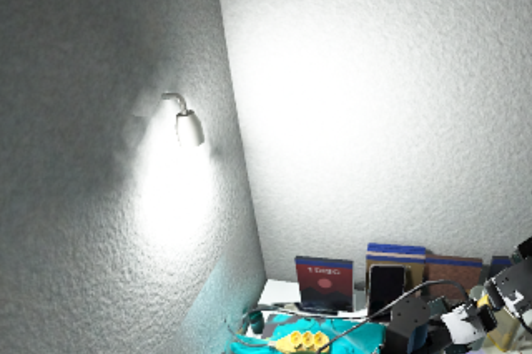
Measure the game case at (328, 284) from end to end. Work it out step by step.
True size ≈ 13.2 cm
Edges: (299, 284), (353, 284)
Size in the image = 353 - 299 = 54 px
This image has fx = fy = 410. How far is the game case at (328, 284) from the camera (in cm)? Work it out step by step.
Distance = focal length * true size / size in the image = 410 * 13.2 / 54 = 100.2 cm
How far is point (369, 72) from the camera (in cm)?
72.1
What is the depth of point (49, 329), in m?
0.394
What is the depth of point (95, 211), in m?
0.467
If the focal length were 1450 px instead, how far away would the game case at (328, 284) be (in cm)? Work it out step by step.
Distance = focal length * true size / size in the image = 1450 * 13.2 / 54 = 354.4 cm
